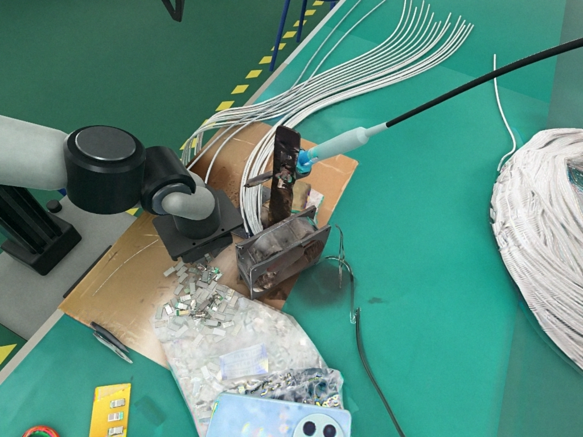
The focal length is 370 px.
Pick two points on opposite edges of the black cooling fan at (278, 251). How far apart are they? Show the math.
True size ≈ 12.9 cm
Opposite edges: (238, 275), (318, 228)
Size in the image = √((318 - 238)² + (275 - 228)²) = 93 px
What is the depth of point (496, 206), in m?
0.653
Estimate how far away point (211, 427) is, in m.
0.423
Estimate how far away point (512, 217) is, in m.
0.608
